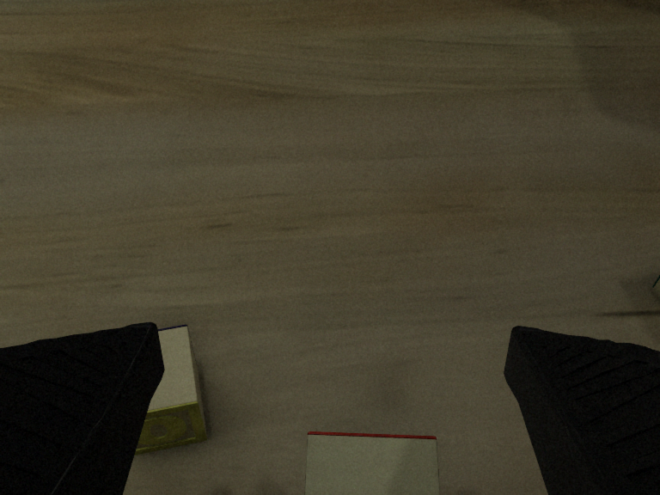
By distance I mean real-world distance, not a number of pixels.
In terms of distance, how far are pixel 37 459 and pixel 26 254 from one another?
22.0cm

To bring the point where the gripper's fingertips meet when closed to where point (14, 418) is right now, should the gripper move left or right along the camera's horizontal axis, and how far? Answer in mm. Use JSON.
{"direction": "left", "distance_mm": 48}

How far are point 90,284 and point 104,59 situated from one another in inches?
5.67

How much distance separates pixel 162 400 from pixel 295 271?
0.088 metres

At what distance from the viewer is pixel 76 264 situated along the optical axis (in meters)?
0.302

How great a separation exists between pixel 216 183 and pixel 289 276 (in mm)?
61

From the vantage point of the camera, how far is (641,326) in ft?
0.953

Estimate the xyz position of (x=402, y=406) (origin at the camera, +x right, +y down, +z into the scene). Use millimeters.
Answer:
(26, 57, 267)

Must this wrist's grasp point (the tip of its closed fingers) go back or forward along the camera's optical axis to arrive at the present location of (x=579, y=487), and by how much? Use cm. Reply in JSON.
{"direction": "back", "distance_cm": 4.0}

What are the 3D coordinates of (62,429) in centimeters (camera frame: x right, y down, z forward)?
(-4.1, 2.8, 11.3)

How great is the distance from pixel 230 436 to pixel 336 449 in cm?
10.3

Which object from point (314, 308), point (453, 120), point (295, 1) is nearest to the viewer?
point (314, 308)

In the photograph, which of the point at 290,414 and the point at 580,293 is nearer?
the point at 290,414

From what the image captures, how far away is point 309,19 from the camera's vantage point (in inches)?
16.13

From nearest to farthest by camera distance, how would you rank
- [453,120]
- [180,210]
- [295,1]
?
1. [180,210]
2. [453,120]
3. [295,1]

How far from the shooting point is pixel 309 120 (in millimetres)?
359

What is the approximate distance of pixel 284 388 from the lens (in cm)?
27.0

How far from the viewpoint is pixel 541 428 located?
0.422ft

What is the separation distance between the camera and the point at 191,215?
0.320m

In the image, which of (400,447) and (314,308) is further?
(314,308)

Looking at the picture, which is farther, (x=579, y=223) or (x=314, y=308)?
(x=579, y=223)

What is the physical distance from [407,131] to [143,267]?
0.463 ft

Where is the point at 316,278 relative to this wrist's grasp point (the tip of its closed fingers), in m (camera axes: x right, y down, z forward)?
(-0.006, -0.001, 0.153)

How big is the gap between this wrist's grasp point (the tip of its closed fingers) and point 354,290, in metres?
0.150

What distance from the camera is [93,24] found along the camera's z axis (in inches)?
15.81

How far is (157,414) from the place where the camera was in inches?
9.18

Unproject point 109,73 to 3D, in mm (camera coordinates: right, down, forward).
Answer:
(-112, -89, 377)
